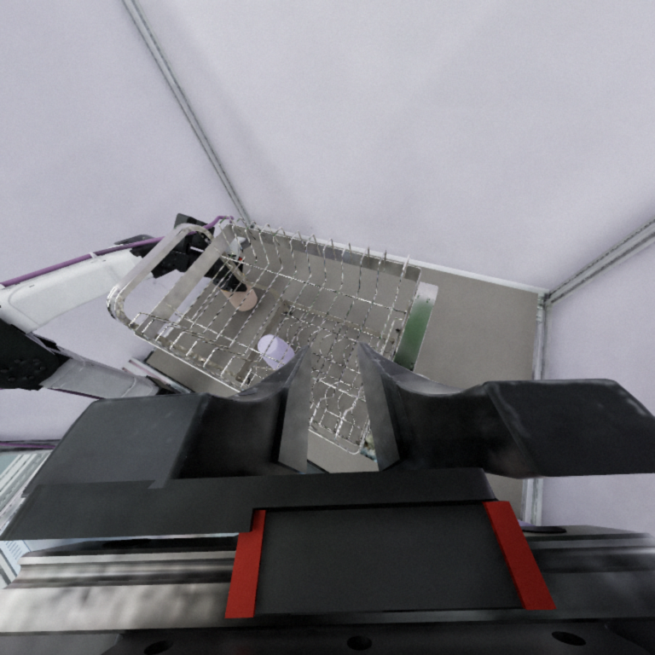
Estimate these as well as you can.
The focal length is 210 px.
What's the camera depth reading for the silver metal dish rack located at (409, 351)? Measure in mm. about 191 millimeters
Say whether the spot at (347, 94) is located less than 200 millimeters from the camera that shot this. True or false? false
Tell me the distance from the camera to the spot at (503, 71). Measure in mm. about 357 millimeters
